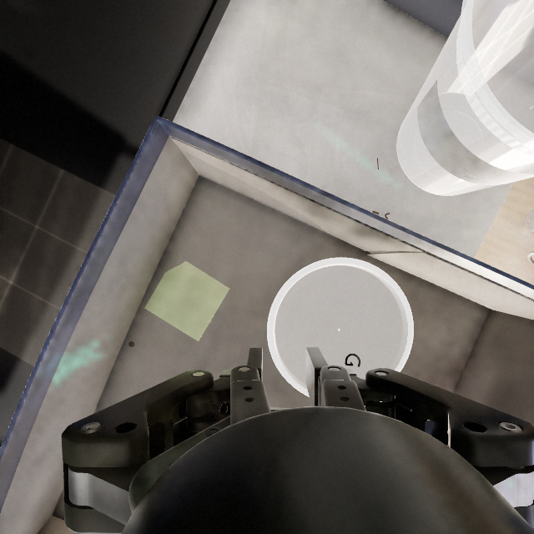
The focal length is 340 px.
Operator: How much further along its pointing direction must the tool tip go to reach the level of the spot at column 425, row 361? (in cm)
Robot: 9 cm
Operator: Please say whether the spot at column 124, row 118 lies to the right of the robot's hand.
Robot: no
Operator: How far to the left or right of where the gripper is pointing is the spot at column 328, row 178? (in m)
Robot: right by 0.04 m
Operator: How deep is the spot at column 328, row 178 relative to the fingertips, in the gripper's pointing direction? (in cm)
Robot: 10 cm
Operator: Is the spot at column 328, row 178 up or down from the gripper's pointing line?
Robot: up
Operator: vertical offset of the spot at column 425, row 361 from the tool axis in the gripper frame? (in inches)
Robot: down by 1 in
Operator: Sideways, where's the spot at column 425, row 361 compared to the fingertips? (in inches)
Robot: right by 5 in
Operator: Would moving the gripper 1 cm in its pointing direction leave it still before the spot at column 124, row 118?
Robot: yes
